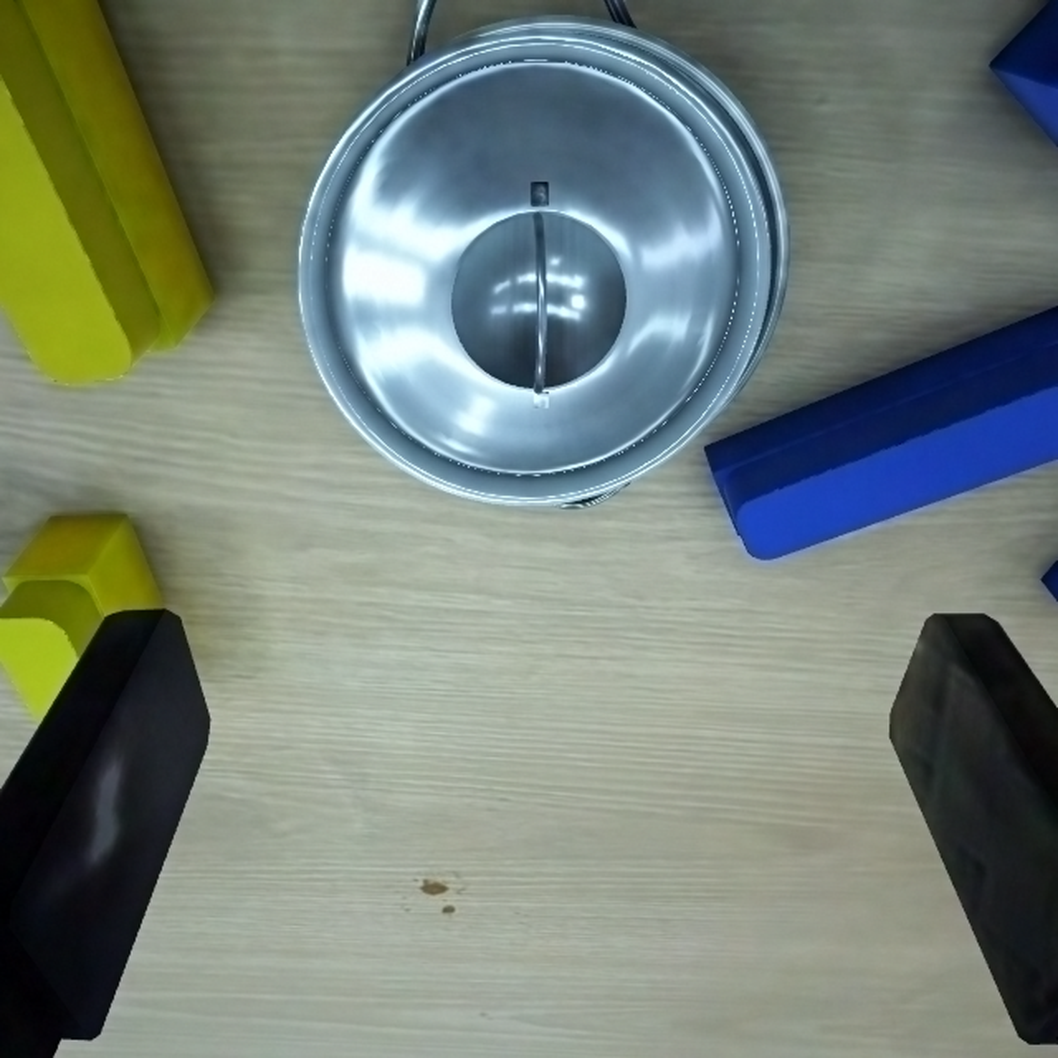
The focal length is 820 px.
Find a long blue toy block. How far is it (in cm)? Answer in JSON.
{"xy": [1000, 420], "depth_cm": 25.3}
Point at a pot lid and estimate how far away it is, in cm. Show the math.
Location: (590, 328)
Endpoints: (296, 268), (772, 268)
Span in the image = 772 - 296 = 476 px
Physical span ~ 12.0 cm
Depth = focal length * physical span / span in the image = 820 * 12.0 / 476 = 20.7 cm
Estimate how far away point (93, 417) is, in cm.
29.7
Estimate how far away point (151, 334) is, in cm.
23.1
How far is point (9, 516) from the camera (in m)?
0.323
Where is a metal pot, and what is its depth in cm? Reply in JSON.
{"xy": [693, 71], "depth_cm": 18.2}
